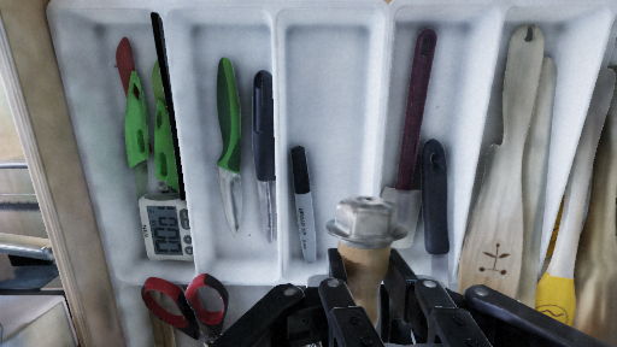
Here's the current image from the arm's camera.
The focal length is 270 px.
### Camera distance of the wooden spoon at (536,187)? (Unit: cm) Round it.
I'd estimate 28 cm.

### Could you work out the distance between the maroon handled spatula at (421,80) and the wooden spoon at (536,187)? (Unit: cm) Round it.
Just about 16 cm.

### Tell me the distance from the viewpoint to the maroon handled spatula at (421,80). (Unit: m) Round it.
About 0.28 m.

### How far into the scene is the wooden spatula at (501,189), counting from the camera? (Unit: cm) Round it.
It's roughly 28 cm from the lens.

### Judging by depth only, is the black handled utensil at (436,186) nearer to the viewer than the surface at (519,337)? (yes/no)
No

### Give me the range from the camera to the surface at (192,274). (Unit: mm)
Approximately 312 mm.

